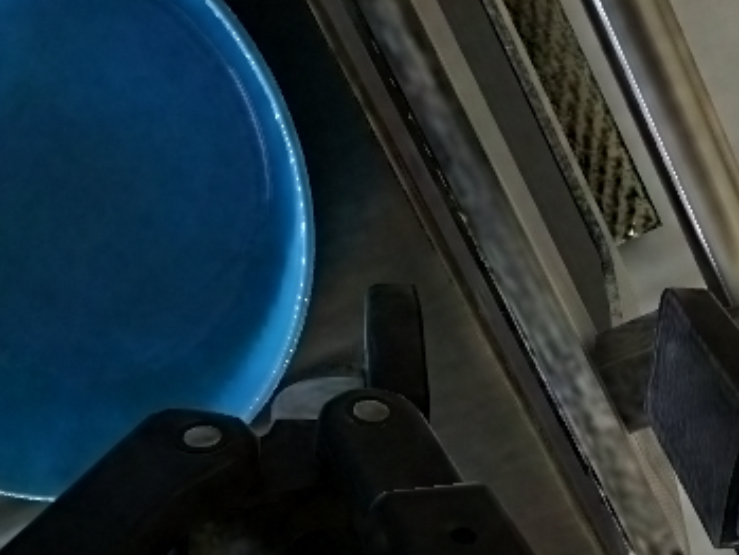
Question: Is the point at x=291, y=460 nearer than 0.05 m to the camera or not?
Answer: No

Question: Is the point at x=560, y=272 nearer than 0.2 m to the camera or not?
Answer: No

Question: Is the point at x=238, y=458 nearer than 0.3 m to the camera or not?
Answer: Yes

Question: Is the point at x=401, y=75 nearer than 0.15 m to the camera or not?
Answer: No

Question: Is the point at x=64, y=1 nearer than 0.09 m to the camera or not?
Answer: No

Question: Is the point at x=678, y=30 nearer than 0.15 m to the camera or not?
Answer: No

